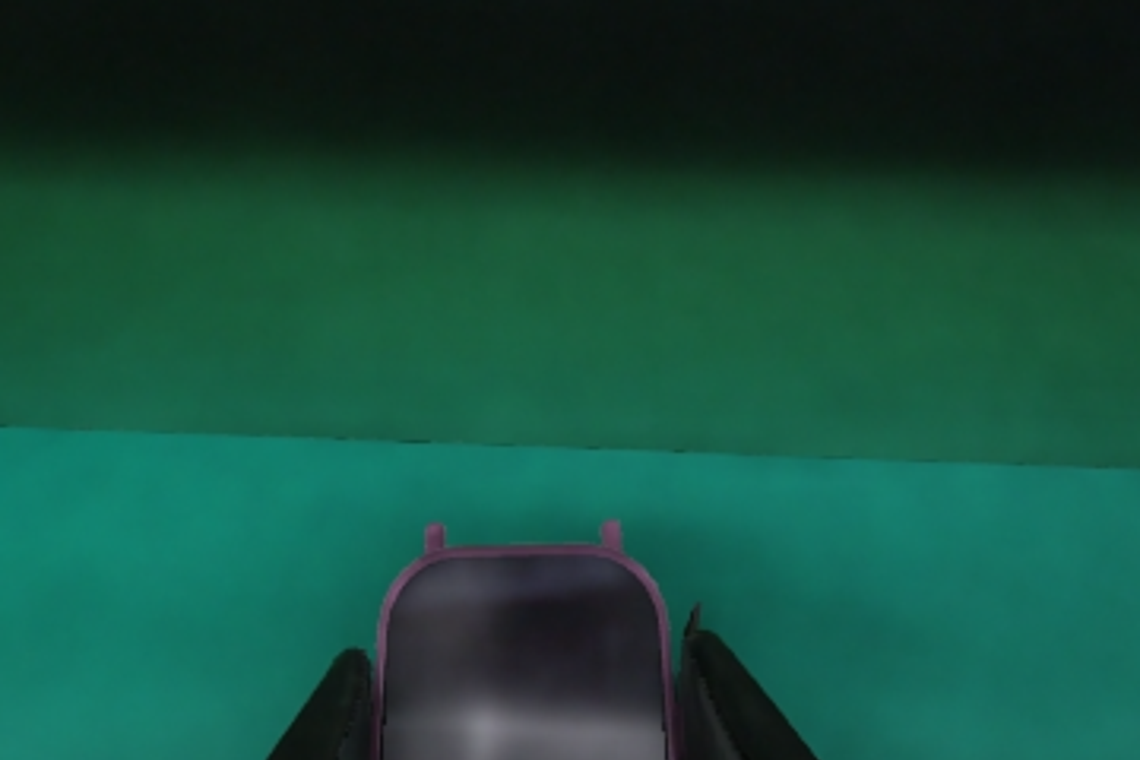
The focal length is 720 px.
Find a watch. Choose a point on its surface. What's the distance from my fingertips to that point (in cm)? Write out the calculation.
Where the fingertips would meet: pixel (529, 670), depth ≈ 9.5 cm
Watch: pixel (508, 695), depth ≈ 8.7 cm
Forward = object depth − fingertip depth = 8.7 − 9.5 = -0.8 cm
Right of the fingertips ≈ -0.2 cm
Down from the fingertips ≈ -0.1 cm
Distance = √(forward² + right² + down²) = √((-0.8)² + (-0.2)² + (-0.1)²) = 0.8 cm
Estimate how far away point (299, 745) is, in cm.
7.3
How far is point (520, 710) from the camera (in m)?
0.09
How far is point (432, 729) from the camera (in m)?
0.09
